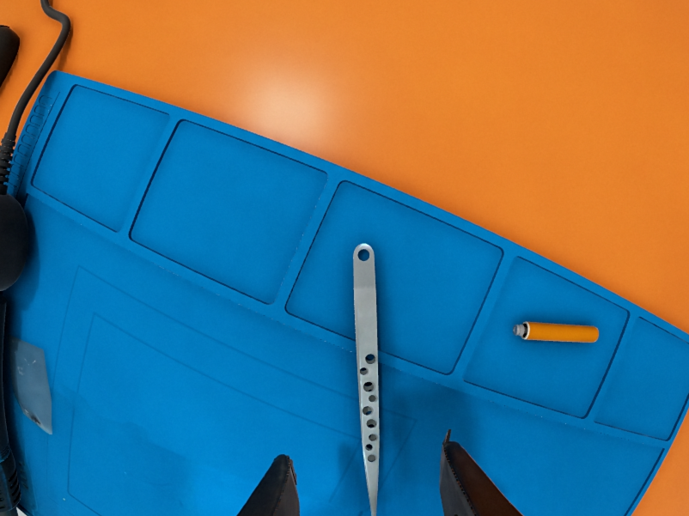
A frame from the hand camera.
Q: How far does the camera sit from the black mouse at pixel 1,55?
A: 152 millimetres
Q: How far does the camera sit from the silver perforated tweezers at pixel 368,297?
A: 153 millimetres
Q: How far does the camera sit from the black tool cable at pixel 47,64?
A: 154 millimetres
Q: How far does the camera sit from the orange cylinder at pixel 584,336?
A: 149 millimetres
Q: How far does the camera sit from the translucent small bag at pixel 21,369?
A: 159 millimetres
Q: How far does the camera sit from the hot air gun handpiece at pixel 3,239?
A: 137 millimetres
